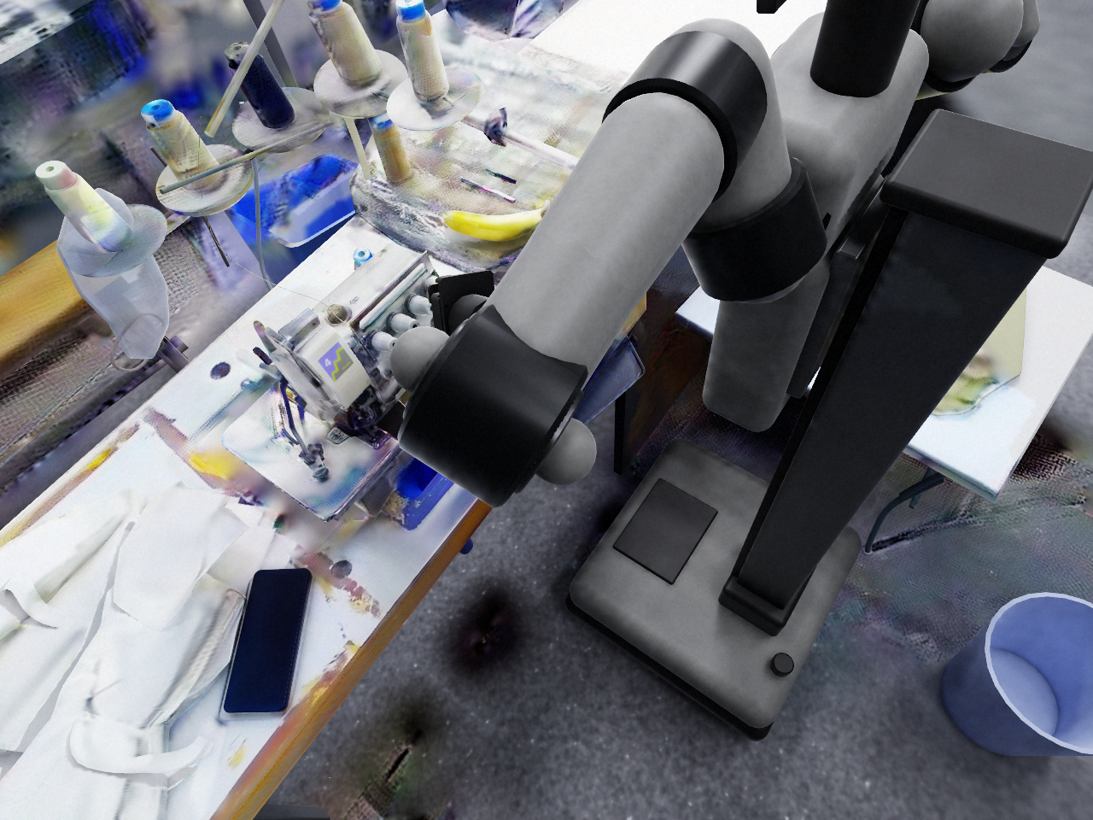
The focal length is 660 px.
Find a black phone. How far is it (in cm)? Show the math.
Location: (264, 654)
Endpoints: (239, 635), (298, 646)
Size in the image = √((298 − 239)² + (646 − 635)²) = 60 px
Actual size ≈ 7.7 cm
Distance = focal length × actual size / size in the image = 660 × 7.7 / 60 = 84.7 cm
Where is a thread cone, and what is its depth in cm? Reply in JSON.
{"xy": [422, 34], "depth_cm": 81.2}
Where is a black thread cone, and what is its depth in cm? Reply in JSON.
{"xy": [280, 110], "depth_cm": 95.0}
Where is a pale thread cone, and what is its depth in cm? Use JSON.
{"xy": [92, 208], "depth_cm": 80.7}
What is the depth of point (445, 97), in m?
0.889
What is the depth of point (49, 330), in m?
1.598
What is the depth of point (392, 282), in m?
0.804
